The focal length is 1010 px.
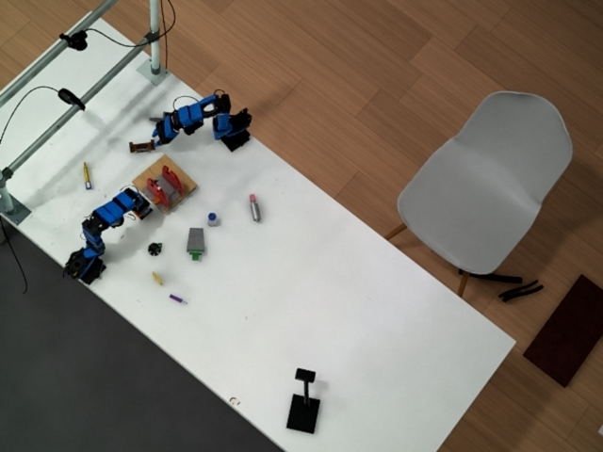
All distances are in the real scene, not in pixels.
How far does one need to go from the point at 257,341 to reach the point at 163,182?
0.591 metres

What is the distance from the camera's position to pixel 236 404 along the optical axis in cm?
301.1

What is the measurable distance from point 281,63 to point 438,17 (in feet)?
2.499

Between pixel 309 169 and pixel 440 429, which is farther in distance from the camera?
pixel 309 169

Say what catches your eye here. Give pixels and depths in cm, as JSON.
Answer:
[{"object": "board", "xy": [182, 176], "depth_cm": 323.4}, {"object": "chair", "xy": [465, 195], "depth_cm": 371.4}, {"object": "desk stand", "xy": [304, 411], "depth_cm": 301.6}, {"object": "dark brown rectangle", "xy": [583, 329], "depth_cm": 401.8}]

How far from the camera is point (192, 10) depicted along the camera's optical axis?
4.374 metres

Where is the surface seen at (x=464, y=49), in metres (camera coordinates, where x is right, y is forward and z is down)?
(0.718, 4.471, -0.781)

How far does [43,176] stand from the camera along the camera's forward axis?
10.525ft

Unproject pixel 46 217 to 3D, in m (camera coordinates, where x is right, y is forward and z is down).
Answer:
(-0.796, 3.158, -0.028)

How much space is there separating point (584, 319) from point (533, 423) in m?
0.480

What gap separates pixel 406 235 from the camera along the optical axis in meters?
4.098

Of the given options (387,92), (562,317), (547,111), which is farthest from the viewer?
(387,92)

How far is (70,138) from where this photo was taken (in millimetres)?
3268

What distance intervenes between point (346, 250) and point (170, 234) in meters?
0.562

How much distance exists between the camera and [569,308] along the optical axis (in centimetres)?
404.4

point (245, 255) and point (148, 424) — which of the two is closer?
point (245, 255)

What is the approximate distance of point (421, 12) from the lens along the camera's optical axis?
4.517m

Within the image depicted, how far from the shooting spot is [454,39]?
4.485 metres
